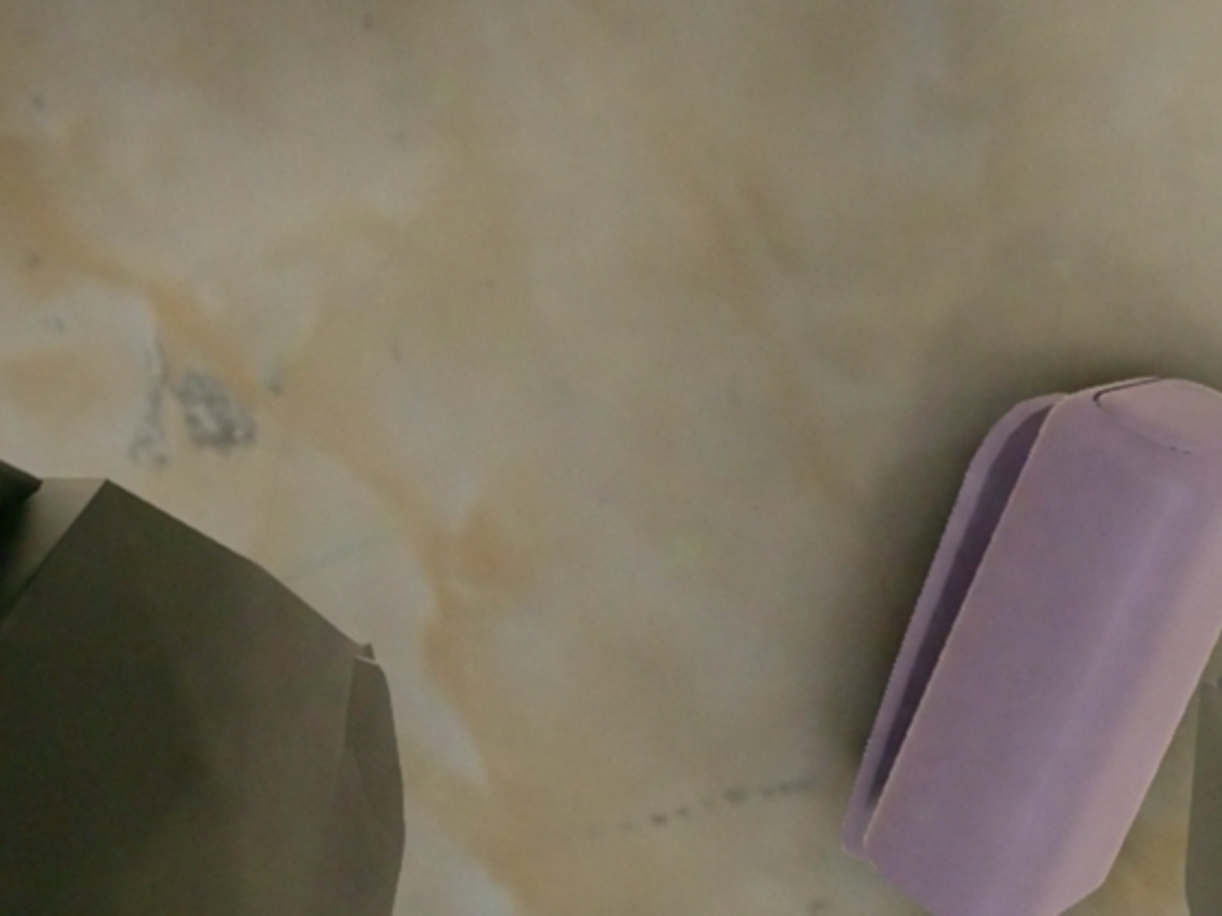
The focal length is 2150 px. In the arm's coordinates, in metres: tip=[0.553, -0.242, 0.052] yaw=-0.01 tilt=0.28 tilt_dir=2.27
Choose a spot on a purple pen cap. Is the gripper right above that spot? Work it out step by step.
Purple pen cap: at (1166, 474)
Going straight down, the gripper lands at: (937, 289)
Offset right in the picture ≈ 0.019 m
Offset up in the picture ≈ -0.007 m
Picture right, in the arm's axes = (cos(yaw), sin(yaw)) = (cos(-0.01), sin(-0.01)) = (1.000, -0.010)
Picture up, in the arm's axes = (-sin(yaw), cos(yaw)) = (0.010, 1.000)
Move = offset right * picture right + offset up * picture up = 0.019 * (1.000, -0.010) + (-0.007) * (0.010, 1.000) = (0.019, -0.007) m
Goal = tip + move = (0.553, -0.242) + (0.019, -0.007) = (0.572, -0.249) m
Distance to move = sqrt(0.019^2 + (-0.007)^2) = 0.02025 m
Lined up (within 0.02 m)? 0.02025 >= 0.02, so no
